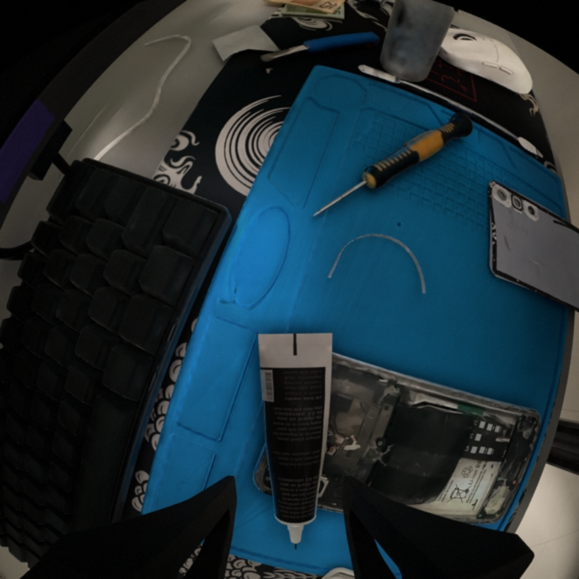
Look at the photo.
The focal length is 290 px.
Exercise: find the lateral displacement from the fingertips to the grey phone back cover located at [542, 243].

It comes to 17.7 cm right.

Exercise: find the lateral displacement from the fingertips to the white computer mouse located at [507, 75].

It comes to 20.8 cm right.

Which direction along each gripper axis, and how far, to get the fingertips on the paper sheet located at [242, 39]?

Go 4.1 cm left, 29.6 cm up and 8.6 cm forward.

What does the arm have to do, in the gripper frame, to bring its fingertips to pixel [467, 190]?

The TCP reaches pixel [467, 190] after a tool-frame translation of 11.5 cm right, 14.2 cm up and 5.9 cm forward.

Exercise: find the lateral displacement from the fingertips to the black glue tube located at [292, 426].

It comes to 0.1 cm right.

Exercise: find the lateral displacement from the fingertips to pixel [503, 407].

It comes to 11.9 cm right.

